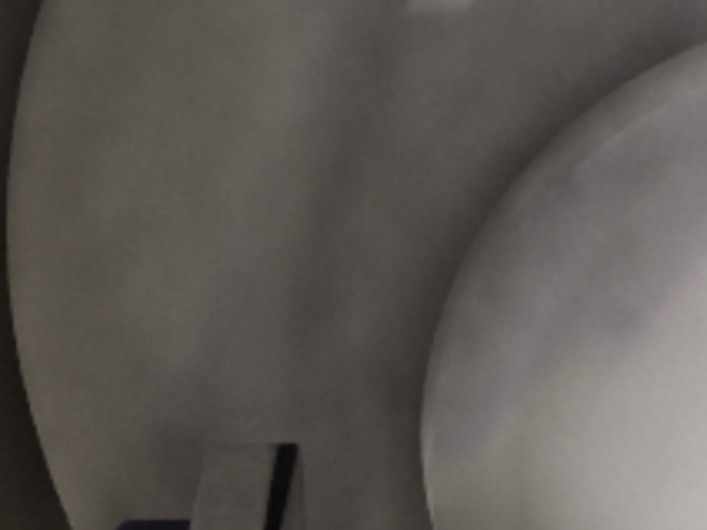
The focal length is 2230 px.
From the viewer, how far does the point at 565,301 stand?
0.179 metres

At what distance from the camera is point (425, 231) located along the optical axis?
0.606 feet

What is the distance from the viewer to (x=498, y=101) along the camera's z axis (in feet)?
0.594

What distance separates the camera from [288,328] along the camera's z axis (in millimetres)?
190

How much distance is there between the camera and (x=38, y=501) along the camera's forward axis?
0.240 m

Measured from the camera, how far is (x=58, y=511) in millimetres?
240

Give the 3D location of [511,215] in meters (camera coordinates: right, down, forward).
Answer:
(0.013, -0.004, 0.179)

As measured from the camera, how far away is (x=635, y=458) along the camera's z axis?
0.183 metres

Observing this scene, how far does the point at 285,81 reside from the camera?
187 millimetres

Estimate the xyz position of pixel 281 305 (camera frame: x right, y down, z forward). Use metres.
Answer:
(-0.006, 0.003, 0.190)

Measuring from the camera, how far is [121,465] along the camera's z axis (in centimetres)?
20.7
